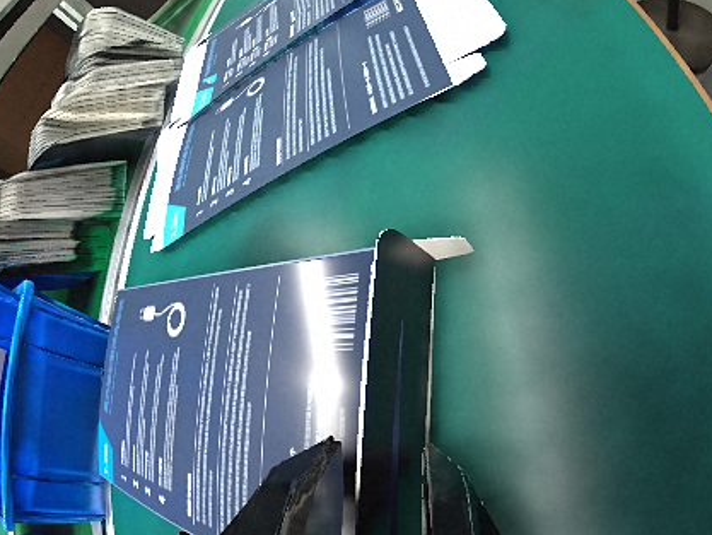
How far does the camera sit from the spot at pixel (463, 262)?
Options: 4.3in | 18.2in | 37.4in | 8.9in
4.3in
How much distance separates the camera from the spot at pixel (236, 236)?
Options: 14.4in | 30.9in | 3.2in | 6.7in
6.7in
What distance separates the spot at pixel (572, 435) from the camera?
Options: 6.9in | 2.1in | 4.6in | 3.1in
3.1in
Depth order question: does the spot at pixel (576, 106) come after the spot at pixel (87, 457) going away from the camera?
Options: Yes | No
No
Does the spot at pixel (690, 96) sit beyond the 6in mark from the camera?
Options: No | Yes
No
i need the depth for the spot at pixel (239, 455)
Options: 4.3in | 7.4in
4.3in
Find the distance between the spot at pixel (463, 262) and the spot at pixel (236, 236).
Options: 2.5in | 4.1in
4.1in
